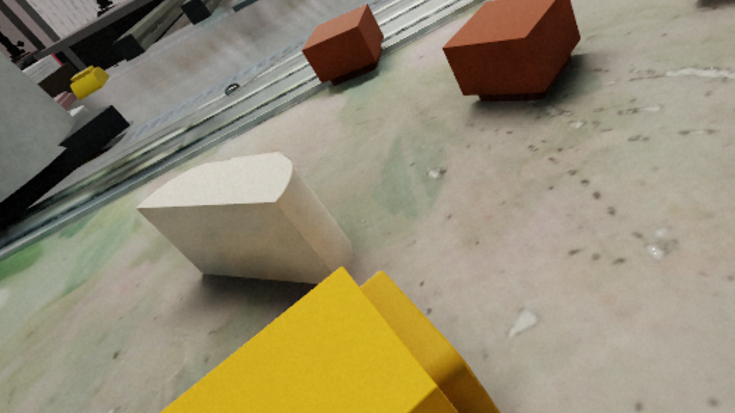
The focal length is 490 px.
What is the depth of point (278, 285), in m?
0.14
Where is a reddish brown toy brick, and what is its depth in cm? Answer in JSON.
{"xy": [333, 45], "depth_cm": 23.5}
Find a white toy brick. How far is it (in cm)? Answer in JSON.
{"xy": [270, 211], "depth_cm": 11.6}
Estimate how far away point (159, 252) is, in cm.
19.1
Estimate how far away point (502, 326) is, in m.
0.10
